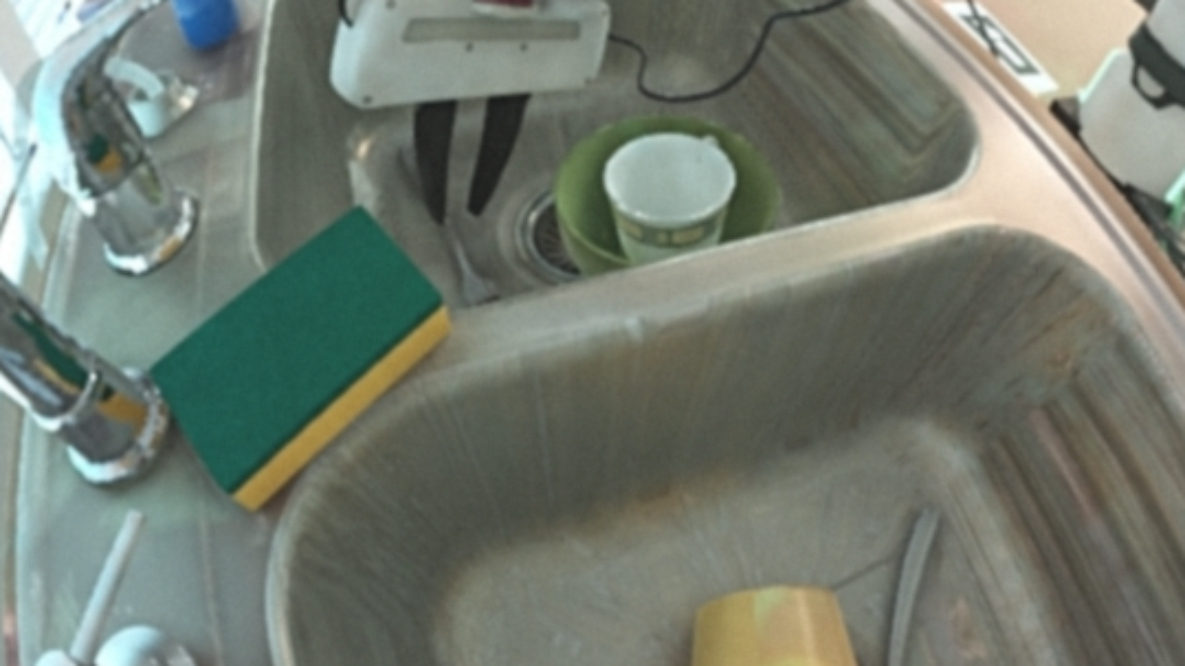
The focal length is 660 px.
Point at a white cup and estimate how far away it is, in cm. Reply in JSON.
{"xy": [673, 201], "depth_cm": 48.6}
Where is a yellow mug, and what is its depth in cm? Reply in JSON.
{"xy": [763, 660], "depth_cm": 26.6}
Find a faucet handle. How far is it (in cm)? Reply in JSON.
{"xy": [80, 128], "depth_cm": 18.6}
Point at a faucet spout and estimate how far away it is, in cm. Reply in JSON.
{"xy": [135, 414], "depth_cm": 19.5}
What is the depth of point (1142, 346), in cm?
24.5
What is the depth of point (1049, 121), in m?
0.334
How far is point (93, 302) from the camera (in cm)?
23.7
